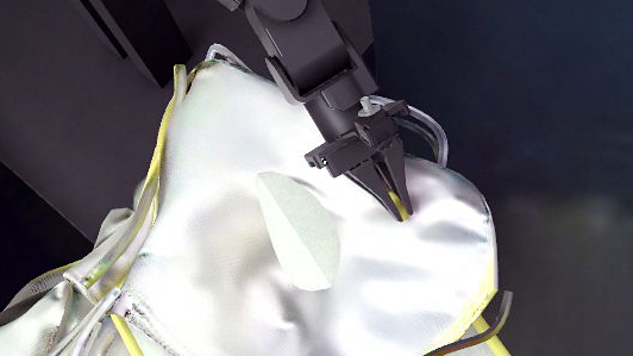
(1) Estimate how far from the lens the grey bag at 296,244 is. Answer in a sentence.
Solution: The distance from the camera to the grey bag at 296,244 comes out to 75.6 cm.
(2) Tell me the distance from the camera to the spot at pixel 489,229. Answer in a sentence.
Solution: By my estimate, the spot at pixel 489,229 is 68.4 cm from the camera.
(3) Can you tell how far the spot at pixel 264,339 is from the camera? Answer in a sentence.
Solution: From where the picture was taken, the spot at pixel 264,339 is about 73.4 cm away.
